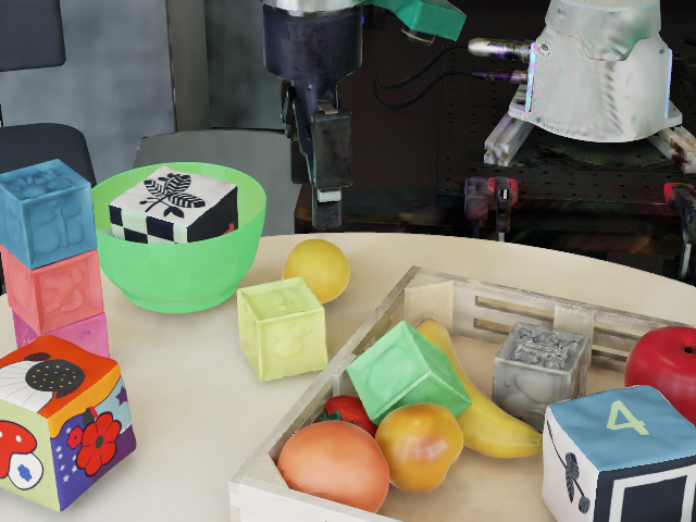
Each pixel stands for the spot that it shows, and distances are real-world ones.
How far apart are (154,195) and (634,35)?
55.6 centimetres

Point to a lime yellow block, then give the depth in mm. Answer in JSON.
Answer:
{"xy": [290, 314], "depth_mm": 979}

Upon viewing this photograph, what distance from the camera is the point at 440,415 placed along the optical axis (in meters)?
0.853

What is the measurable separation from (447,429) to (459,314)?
201 millimetres

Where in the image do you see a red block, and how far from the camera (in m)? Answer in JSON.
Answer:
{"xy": [62, 300], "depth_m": 0.961}

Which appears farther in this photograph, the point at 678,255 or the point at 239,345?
the point at 678,255

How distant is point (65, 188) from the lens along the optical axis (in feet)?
3.043

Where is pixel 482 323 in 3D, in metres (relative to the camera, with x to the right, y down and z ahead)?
(0.109, 0.051, 1.073)

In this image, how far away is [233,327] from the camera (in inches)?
42.08

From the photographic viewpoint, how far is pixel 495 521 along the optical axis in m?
0.848

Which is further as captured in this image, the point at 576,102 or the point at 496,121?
the point at 496,121

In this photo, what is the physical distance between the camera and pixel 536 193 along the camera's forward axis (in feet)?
4.401

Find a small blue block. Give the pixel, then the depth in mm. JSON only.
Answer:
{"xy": [28, 203], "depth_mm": 914}

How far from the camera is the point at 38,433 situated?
2.725 feet

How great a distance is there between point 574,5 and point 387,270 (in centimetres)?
38.7

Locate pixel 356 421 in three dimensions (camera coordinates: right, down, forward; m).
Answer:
(0.005, 0.107, 0.881)

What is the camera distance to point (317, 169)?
969mm

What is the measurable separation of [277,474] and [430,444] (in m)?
0.100

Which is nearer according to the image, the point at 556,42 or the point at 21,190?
the point at 21,190

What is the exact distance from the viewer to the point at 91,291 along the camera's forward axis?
0.977 m
